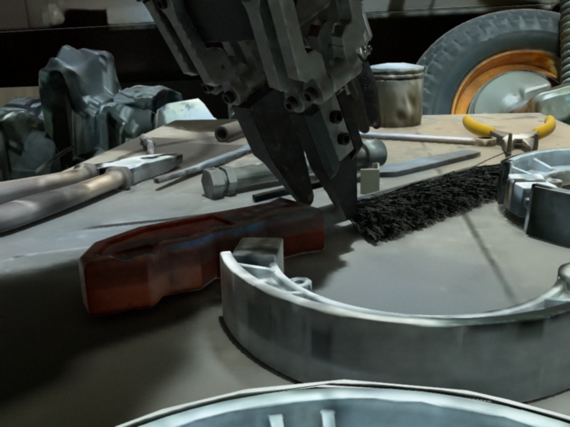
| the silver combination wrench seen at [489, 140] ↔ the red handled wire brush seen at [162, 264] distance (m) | 0.34 |
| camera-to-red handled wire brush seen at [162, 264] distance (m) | 0.21 |
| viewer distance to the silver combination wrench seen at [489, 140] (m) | 0.47 |
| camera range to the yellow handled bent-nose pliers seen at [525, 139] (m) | 0.45 |
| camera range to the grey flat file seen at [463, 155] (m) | 0.42 |
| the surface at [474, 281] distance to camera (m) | 0.22 |
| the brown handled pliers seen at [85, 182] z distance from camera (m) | 0.34 |
